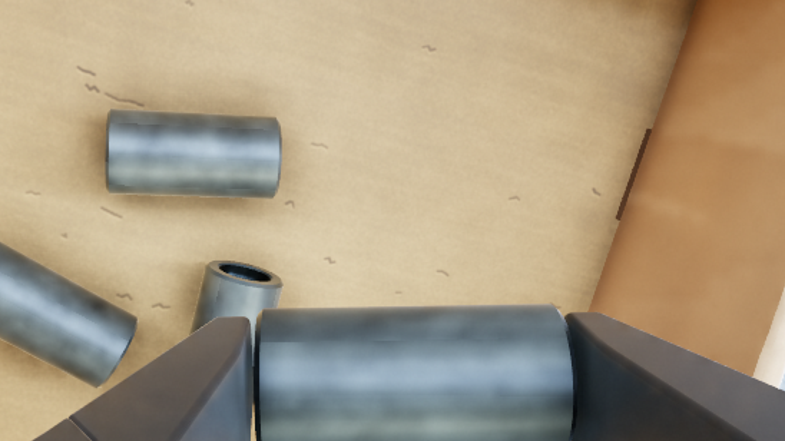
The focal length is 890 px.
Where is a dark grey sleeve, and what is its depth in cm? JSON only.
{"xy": [513, 384], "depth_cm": 9.8}
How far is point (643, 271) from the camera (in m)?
0.208
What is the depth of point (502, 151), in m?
0.213
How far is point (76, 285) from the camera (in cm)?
19.2
